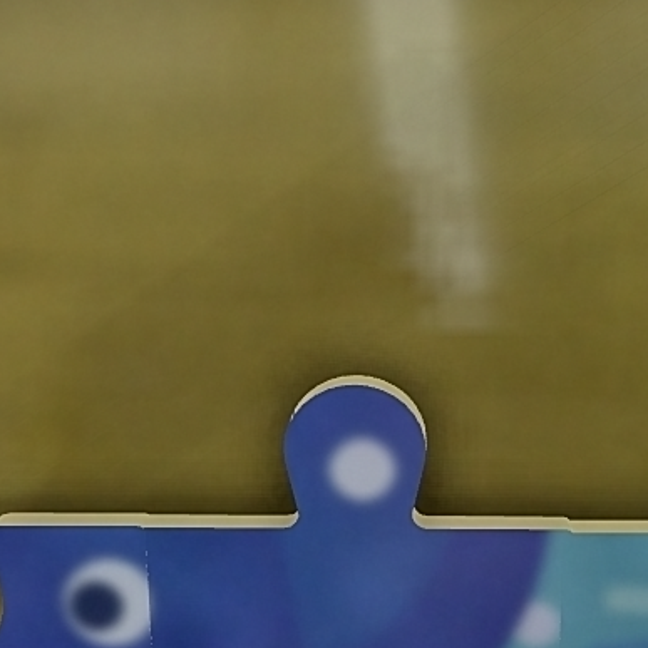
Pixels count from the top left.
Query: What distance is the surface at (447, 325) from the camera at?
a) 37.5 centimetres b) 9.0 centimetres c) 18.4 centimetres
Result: b
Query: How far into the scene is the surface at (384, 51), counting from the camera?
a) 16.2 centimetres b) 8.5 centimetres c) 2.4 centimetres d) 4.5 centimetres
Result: b
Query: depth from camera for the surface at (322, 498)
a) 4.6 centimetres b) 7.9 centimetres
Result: b
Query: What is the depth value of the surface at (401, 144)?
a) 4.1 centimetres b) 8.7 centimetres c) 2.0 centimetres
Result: b
